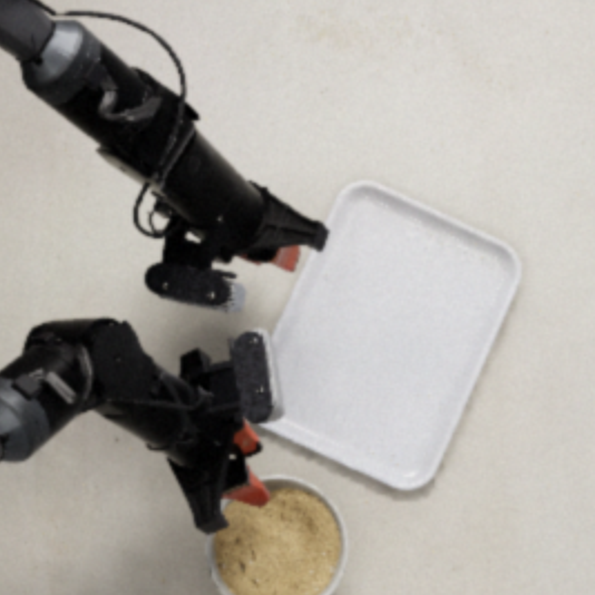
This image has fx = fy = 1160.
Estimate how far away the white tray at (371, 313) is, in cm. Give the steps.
Real span ≈ 26.1 cm
Edge pixels: (329, 458), (441, 212)
Span in the image = sqrt((441 - 329)^2 + (458 - 212)^2) = 270 px
Distance = focal length * real span / span in the image = 1160 * 26.1 / 270 = 112.1 cm
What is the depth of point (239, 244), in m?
0.95
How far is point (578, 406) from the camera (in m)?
1.11
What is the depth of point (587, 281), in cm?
112.7
